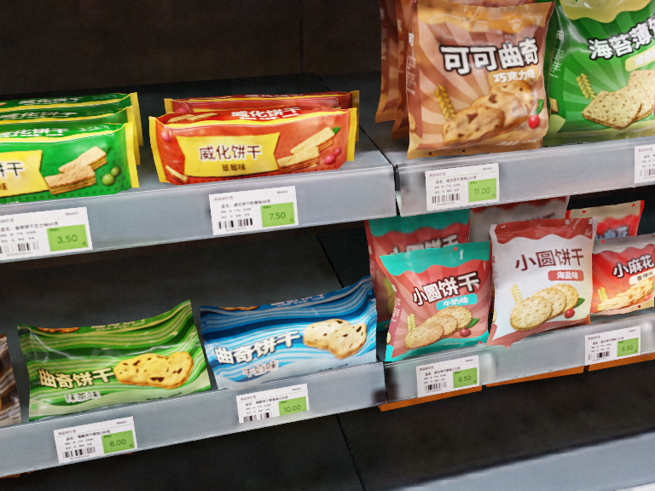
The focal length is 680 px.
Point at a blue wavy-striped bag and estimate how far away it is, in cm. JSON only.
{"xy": [340, 323], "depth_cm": 76.5}
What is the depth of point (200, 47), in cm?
91.2
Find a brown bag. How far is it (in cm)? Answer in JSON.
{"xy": [478, 87], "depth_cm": 65.6}
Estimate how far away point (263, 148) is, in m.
0.631
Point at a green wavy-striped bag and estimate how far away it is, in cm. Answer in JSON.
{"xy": [59, 361], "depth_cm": 72.2}
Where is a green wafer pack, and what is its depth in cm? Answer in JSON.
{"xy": [107, 146], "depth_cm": 58.8}
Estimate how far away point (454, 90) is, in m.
0.653
